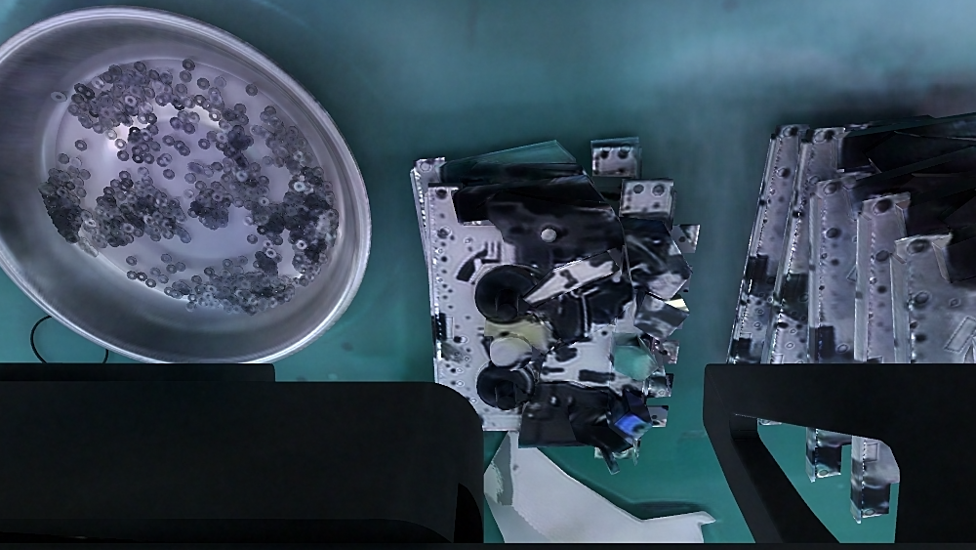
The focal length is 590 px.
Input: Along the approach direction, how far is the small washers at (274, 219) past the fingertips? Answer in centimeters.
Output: I'd say 8.2 cm.
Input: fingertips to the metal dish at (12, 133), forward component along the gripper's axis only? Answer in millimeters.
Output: 65 mm forward.
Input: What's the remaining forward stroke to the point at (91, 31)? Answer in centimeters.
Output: It's 4.7 cm.
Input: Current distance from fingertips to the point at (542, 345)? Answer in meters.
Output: Looks like 0.076 m.
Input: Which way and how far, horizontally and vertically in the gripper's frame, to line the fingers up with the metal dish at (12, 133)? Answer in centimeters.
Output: Move 15.7 cm left and 6.0 cm up.
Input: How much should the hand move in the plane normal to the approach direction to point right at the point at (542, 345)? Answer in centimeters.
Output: Move the gripper 1.9 cm right and 1.4 cm down.
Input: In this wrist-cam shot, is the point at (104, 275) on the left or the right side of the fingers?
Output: Left, I think.
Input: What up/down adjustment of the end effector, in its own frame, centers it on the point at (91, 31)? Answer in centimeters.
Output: For the arm to point straight at the point at (91, 31), its up/down shift in gripper coordinates is 9.0 cm up.
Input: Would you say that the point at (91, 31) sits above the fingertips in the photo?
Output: Yes.
